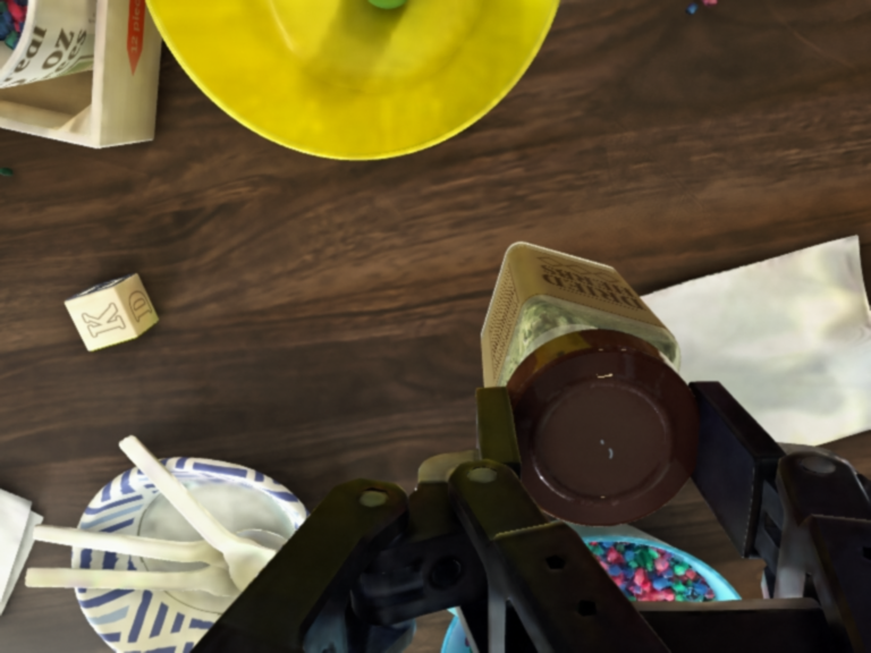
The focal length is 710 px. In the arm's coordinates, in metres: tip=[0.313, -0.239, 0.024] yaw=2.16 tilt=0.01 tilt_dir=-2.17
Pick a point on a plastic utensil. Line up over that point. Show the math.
Plastic utensil: pixel (81, 578)
Spot straight below the gripper: (582, 402)
Offset right in the picture ≈ -0.250 m
Offset up in the picture ≈ -0.181 m
Picture right, in the arm's axes = (cos(yaw), sin(yaw)) = (cos(2.16), sin(2.16)) = (-0.556, 0.831)
Picture up, in the arm's axes = (-sin(yaw), cos(yaw)) = (-0.831, -0.556)
Move = offset right · picture right + offset up · picture up = -0.250 · (-0.556, 0.831) + (-0.181) · (-0.831, -0.556) = (0.289, -0.107) m
Goal = tip + move = (0.313, -0.239) + (0.289, -0.107) = (0.602, -0.346) m
Length of the move = √(0.289² + (-0.107)²) = 0.308 m
Lined up already (within 0.02 m)? 0.308 ≥ 0.02, so no
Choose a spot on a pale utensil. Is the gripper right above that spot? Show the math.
Pale utensil: pixel (245, 551)
Spot straight below the gripper: (582, 402)
Offset right in the picture ≈ -0.161 m
Offset up in the picture ≈ -0.181 m
Picture right, in the arm's axes = (cos(yaw), sin(yaw)) = (cos(2.16), sin(2.16)) = (-0.556, 0.831)
Picture up, in the arm's axes = (-sin(yaw), cos(yaw)) = (-0.831, -0.556)
Move = offset right · picture right + offset up · picture up = -0.161 · (-0.556, 0.831) + (-0.181) · (-0.831, -0.556) = (0.240, -0.033) m
Goal = tip + move = (0.313, -0.239) + (0.240, -0.033) = (0.553, -0.272) m
Length of the move = √(0.240² + (-0.033)²) = 0.242 m
Lined up (within 0.02 m)? 0.242 ≥ 0.02, so no
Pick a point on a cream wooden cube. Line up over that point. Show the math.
Cream wooden cube: pixel (132, 314)
Spot straight below the gripper: (582, 402)
Offset right in the picture ≈ -0.201 m
Offset up in the picture ≈ -0.029 m, after correcting for the viewing angle (in raw pixels, the point is above the landing spot)
Picture right, in the arm's axes = (cos(yaw), sin(yaw)) = (cos(2.16), sin(2.16)) = (-0.556, 0.831)
Picture up, in the arm's axes = (-sin(yaw), cos(yaw)) = (-0.831, -0.556)
Move = offset right · picture right + offset up · picture up = -0.201 · (-0.556, 0.831) + (-0.029) · (-0.831, -0.556) = (0.136, -0.151) m
Goal = tip + move = (0.313, -0.239) + (0.136, -0.151) = (0.449, -0.390) m
Length of the move = √(0.136² + (-0.151)²) = 0.203 m
Lined up already (within 0.02 m)? 0.203 ≥ 0.02, so no
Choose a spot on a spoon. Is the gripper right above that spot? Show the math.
Spoon: pixel (176, 550)
Spot straight below the gripper: (582, 402)
Offset right in the picture ≈ -0.197 m
Offset up in the picture ≈ -0.170 m
Picture right, in the arm's axes = (cos(yaw), sin(yaw)) = (cos(2.16), sin(2.16)) = (-0.556, 0.831)
Picture up, in the arm's axes = (-sin(yaw), cos(yaw)) = (-0.831, -0.556)
Move = offset right · picture right + offset up · picture up = -0.197 · (-0.556, 0.831) + (-0.170) · (-0.831, -0.556) = (0.251, -0.069) m
Goal = tip + move = (0.313, -0.239) + (0.251, -0.069) = (0.564, -0.308) m
Length of the move = √(0.251² + (-0.069)²) = 0.260 m
Lined up (within 0.02 m)? 0.260 ≥ 0.02, so no
